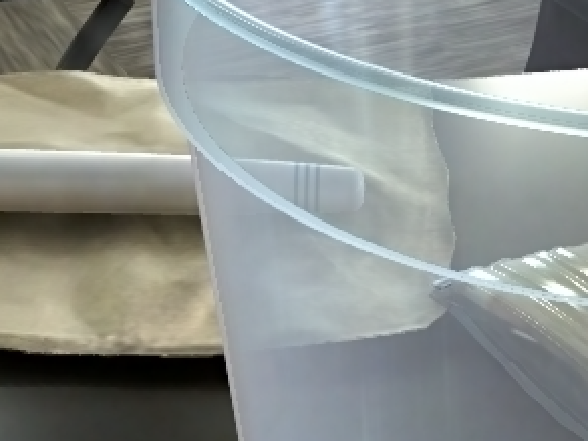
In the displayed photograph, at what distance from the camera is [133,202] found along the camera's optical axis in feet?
0.961

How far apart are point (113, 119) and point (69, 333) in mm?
80

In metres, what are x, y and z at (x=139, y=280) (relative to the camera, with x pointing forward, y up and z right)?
(0.279, -0.011, -0.028)

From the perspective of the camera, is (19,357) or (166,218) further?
(166,218)

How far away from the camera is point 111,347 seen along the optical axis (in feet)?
0.862

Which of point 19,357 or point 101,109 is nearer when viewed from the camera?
point 19,357

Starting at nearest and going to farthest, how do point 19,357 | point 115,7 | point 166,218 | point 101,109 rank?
point 19,357, point 166,218, point 101,109, point 115,7

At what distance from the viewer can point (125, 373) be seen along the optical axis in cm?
26.2

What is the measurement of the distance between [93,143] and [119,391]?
8.1 centimetres

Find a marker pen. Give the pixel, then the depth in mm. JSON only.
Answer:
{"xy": [113, 184], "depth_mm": 292}

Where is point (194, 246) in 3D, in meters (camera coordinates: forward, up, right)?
(0.290, -0.005, -0.019)

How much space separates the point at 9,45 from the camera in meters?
2.093

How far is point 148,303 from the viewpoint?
0.273m

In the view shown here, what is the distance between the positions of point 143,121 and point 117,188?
42 millimetres

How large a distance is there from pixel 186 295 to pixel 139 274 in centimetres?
1.1

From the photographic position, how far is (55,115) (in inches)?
13.30

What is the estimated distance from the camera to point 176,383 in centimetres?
26.0

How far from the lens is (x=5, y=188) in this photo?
29.2 cm
